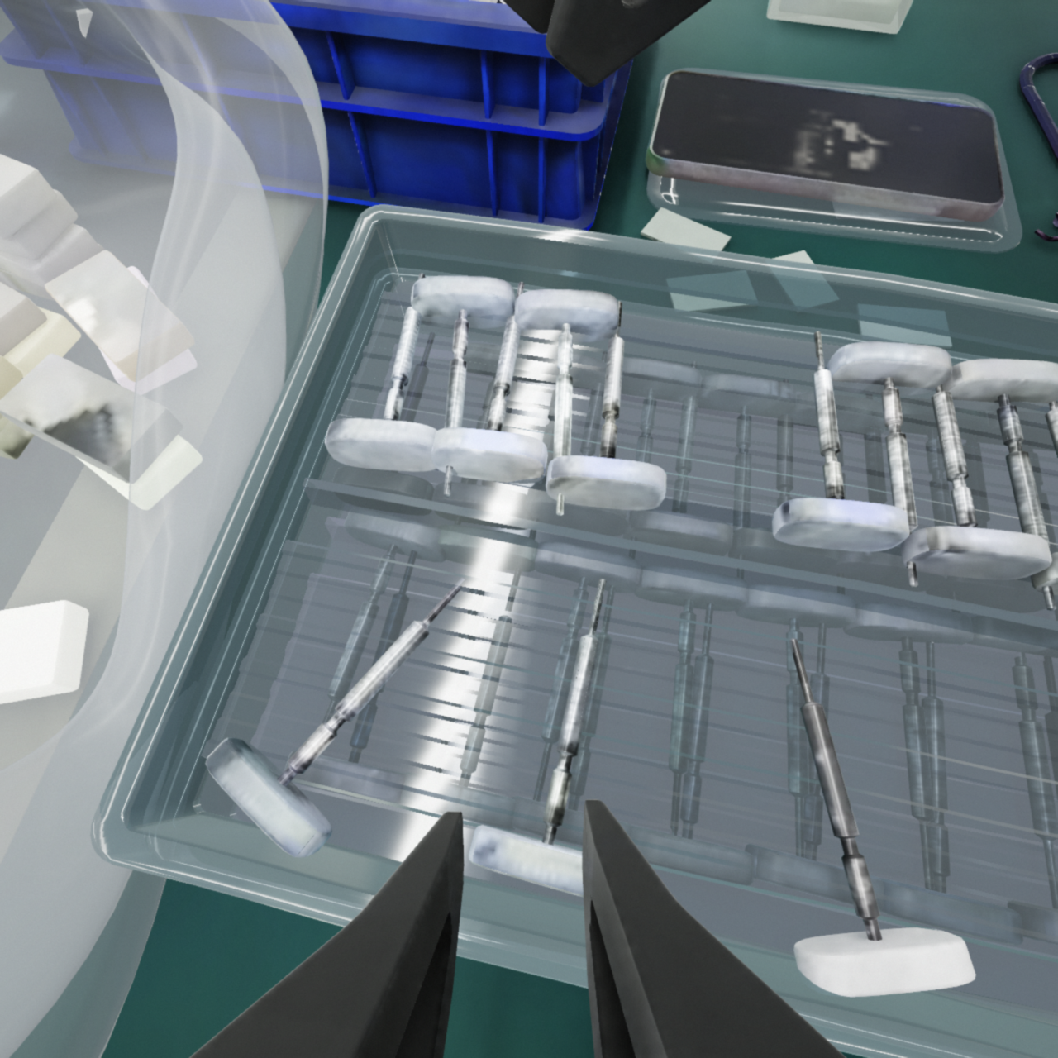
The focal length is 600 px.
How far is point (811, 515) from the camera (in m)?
0.17
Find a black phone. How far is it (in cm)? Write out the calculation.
Position in the image: (944, 182)
Endpoints: (654, 118), (1000, 168)
Apparent size = sqrt((1000 - 654)^2 + (168 - 118)^2) = 350 px
Actual size: about 16.9 cm
Depth = focal length * actual size / apparent size = 600 * 16.9 / 350 = 29.0 cm
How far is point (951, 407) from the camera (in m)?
0.20
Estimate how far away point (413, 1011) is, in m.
0.08
